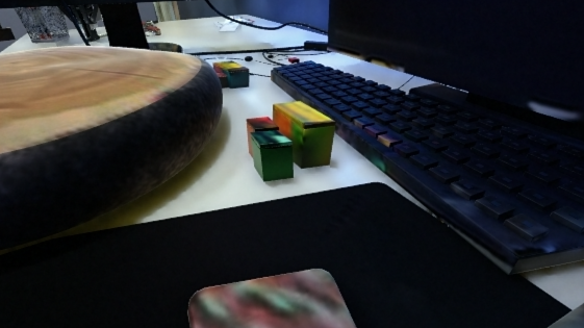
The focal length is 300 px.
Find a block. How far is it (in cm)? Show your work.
Location: (275, 146)
Opposite edges: (270, 131), (276, 179)
Apparent size = sqrt((276 - 270)**2 + (179 - 131)**2) = 48 px
True size ~ 3.9 cm
Distance = focal length * true size / apparent size = 300 * 3.9 / 48 = 24.4 cm
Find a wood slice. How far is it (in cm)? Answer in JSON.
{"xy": [96, 135], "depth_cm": 18.3}
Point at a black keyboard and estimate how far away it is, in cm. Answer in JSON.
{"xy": [505, 219], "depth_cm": 17.3}
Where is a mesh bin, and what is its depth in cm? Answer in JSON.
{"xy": [35, 40], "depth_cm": 78.3}
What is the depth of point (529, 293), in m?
0.15
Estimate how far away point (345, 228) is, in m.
0.19
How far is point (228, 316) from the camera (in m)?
0.13
